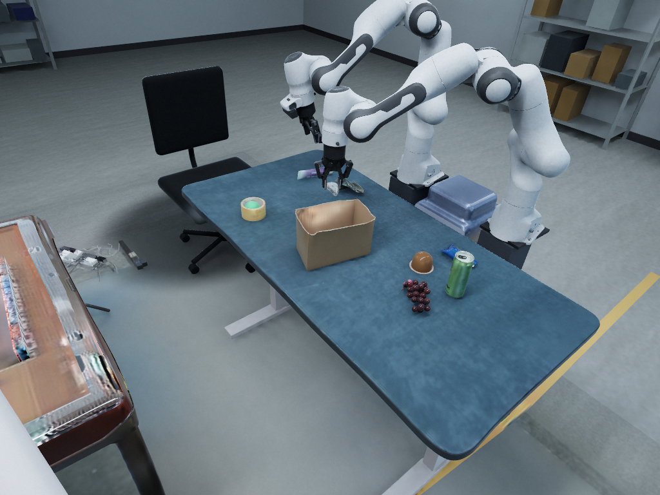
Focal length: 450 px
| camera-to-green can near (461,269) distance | 1.31 metres |
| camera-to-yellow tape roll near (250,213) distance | 1.64 metres |
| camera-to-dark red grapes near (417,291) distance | 1.34 metres |
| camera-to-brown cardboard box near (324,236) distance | 1.38 metres |
